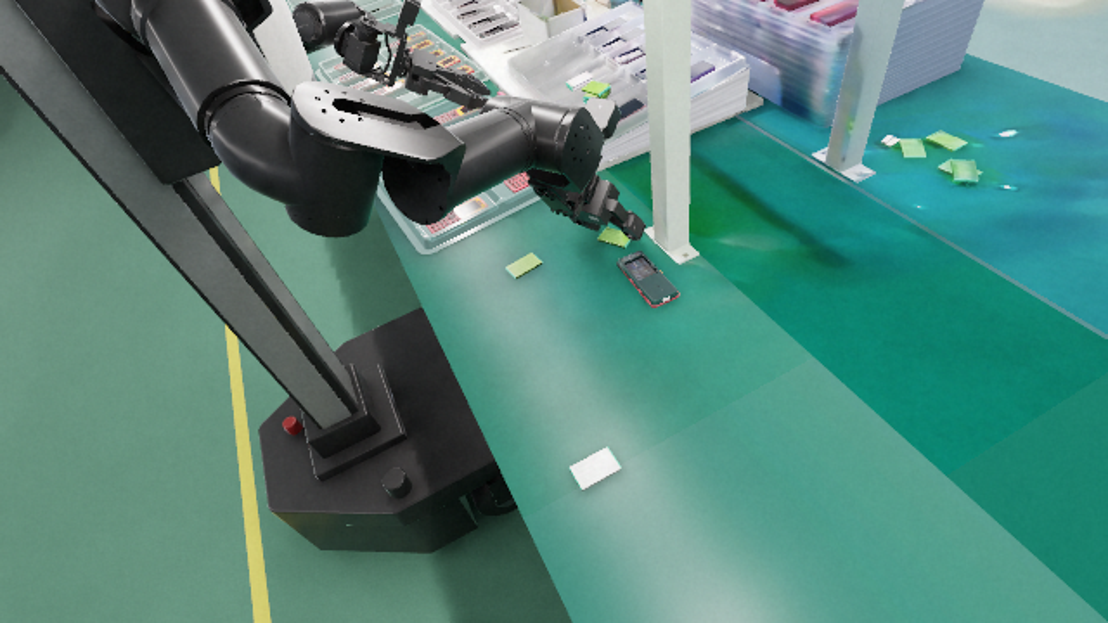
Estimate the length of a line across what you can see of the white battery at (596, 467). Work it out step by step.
Physical span ~ 5.4 cm
Endpoints: (576, 479), (614, 458)
Apparent span = sqrt((614 - 576)**2 + (479 - 458)**2) = 43 px
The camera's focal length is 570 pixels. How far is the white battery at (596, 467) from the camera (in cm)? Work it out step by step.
Distance = focal length * physical span / apparent span = 570 * 5.4 / 43 = 71.6 cm
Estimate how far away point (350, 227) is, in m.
0.52
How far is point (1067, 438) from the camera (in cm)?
64.7
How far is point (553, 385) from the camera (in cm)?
81.3
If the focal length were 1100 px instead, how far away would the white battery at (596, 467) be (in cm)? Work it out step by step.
Distance = focal length * physical span / apparent span = 1100 * 5.4 / 43 = 138.1 cm
